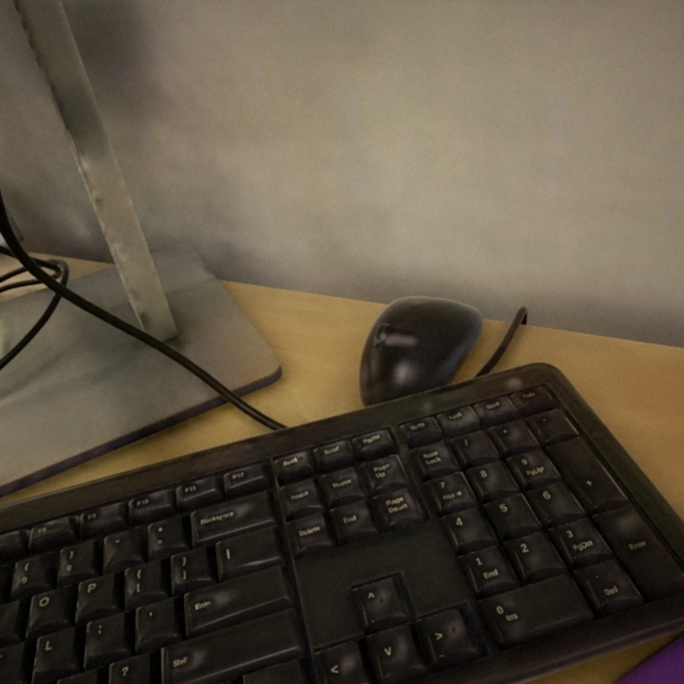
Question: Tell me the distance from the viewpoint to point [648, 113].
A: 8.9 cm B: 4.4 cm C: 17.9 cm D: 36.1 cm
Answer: D

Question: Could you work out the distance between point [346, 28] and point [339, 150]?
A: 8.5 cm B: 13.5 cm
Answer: A

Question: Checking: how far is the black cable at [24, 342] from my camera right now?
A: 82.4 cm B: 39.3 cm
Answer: B

